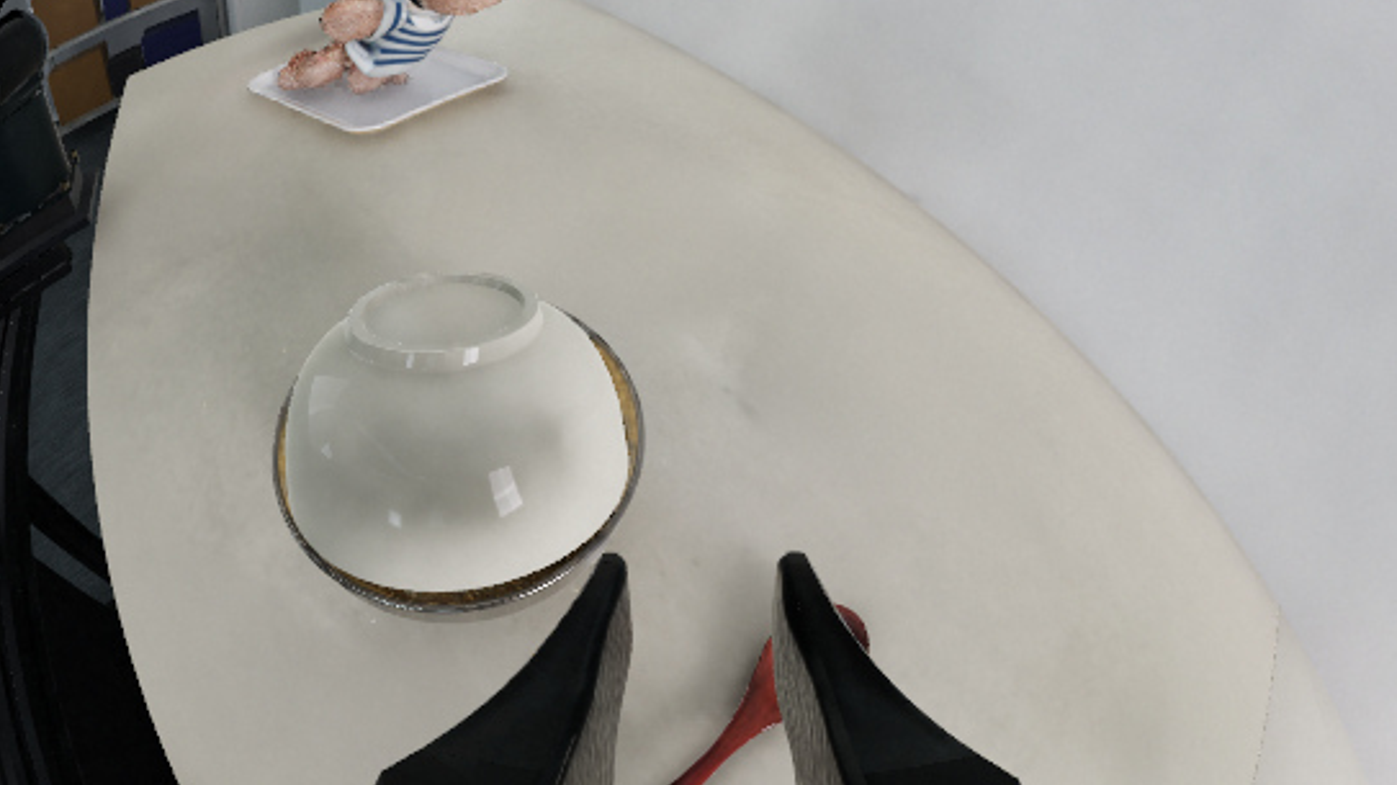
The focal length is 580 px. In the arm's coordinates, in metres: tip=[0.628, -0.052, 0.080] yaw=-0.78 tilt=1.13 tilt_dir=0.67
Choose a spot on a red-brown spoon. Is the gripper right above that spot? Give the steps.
Red-brown spoon: at (757, 706)
Spot straight below the gripper: (625, 689)
Error right in the picture ≈ 0.053 m
Error up in the picture ≈ -0.005 m
Picture right, in the arm's axes = (cos(yaw), sin(yaw)) = (cos(-0.78), sin(-0.78)) = (0.711, -0.703)
Picture up, in the arm's axes = (-sin(yaw), cos(yaw)) = (0.703, 0.711)
Move = error right * picture right + error up * picture up = 0.053 * (0.711, -0.703) + (-0.005) * (0.703, 0.711) = (0.034, -0.041) m
New position = tip + move = (0.628, -0.052) + (0.034, -0.041) = (0.662, -0.093) m
Distance to move = sqrt(0.034^2 + (-0.041)^2) = 0.053 m
Lined up (within 0.02 m)? 0.053 >= 0.02, so no
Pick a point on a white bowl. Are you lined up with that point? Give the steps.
White bowl: at (443, 397)
Spot straight below the gripper: (625, 689)
Error right in the picture ≈ -0.065 m
Error up in the picture ≈ 0.043 m
Picture right, in the arm's axes = (cos(yaw), sin(yaw)) = (cos(-0.78), sin(-0.78)) = (0.711, -0.703)
Picture up, in the arm's axes = (-sin(yaw), cos(yaw)) = (0.703, 0.711)
Move = error right * picture right + error up * picture up = -0.065 * (0.711, -0.703) + 0.043 * (0.703, 0.711) = (-0.016, 0.076) m
New position = tip + move = (0.628, -0.052) + (-0.016, 0.076) = (0.612, 0.024) m
Distance to move = sqrt((-0.016)^2 + 0.076^2) = 0.078 m
Lined up (within 0.02 m)? 0.078 >= 0.02, so no
